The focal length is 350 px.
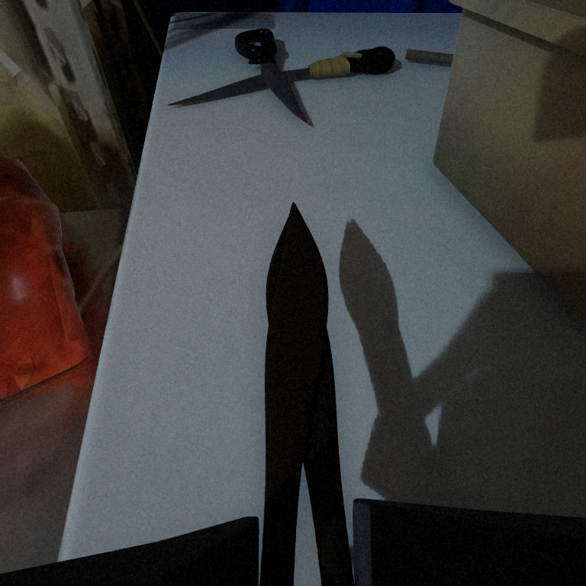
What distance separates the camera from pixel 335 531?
0.065 m

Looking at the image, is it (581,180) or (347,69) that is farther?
(347,69)

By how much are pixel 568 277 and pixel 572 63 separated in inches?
2.98

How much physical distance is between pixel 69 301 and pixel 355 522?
6.49 inches

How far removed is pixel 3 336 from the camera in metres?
0.156

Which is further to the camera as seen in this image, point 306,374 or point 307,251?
point 307,251

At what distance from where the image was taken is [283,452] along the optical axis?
0.072 meters

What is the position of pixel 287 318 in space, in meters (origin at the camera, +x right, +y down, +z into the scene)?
(-0.002, 0.007, 0.097)

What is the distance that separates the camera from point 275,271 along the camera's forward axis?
4.50 inches

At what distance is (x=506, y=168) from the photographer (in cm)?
15.8

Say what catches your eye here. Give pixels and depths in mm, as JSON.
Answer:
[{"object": "black handled scissors", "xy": [272, 72], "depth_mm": 310}]

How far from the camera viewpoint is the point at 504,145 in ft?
0.512

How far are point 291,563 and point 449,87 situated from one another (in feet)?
0.717

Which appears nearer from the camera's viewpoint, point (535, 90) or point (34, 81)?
point (535, 90)

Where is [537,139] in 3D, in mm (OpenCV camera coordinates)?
(97, -61, 139)

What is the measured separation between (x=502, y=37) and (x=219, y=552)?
197 millimetres

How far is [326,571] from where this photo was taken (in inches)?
2.40

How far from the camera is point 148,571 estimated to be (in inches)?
0.89
